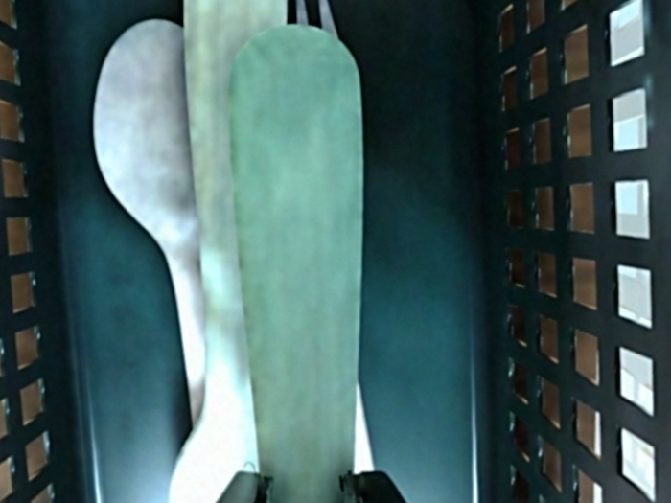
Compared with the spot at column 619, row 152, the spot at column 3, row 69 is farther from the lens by 6 cm.
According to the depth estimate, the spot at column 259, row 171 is 10 cm from the camera.
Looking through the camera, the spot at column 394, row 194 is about 16 cm away.
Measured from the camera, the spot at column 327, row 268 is 10 cm away.
